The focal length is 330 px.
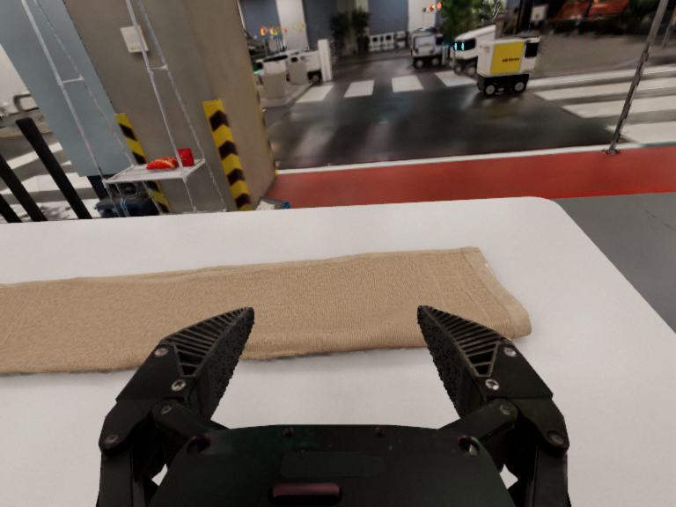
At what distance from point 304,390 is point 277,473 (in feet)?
0.805

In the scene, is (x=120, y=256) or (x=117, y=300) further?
(x=120, y=256)

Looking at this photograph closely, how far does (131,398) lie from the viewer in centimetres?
11.6

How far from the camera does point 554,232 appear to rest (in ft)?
1.524

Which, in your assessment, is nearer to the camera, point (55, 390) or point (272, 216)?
point (55, 390)

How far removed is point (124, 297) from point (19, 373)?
126 mm

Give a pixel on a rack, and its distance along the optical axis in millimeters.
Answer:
(180, 175), 1906 millimeters

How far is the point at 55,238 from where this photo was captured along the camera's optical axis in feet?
2.108

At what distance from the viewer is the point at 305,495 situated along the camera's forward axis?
0.253 feet

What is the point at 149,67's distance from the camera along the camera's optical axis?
1.650 metres

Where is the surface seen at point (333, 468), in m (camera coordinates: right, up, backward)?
(-0.001, -0.051, -0.078)

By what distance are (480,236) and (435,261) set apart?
0.340 feet

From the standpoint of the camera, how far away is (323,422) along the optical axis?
0.283 meters

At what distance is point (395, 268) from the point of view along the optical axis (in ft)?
1.383

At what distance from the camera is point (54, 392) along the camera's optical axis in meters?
0.342

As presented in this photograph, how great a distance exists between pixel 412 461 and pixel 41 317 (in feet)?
1.739

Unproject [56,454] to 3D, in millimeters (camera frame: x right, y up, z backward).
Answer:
(-246, -176, -287)
